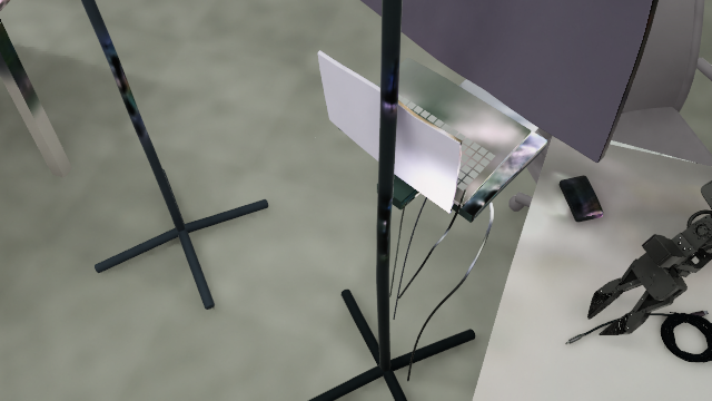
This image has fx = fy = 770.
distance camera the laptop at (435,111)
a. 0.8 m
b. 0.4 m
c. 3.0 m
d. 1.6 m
d.
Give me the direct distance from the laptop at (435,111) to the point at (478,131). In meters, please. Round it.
0.1 m
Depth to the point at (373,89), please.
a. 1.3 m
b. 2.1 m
a.
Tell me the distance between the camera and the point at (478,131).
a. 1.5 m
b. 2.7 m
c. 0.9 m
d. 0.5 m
a.
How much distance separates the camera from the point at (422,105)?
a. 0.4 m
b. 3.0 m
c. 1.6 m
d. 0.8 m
c.
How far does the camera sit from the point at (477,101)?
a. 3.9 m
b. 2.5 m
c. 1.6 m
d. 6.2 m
c.
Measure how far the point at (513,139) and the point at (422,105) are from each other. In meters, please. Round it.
0.2 m
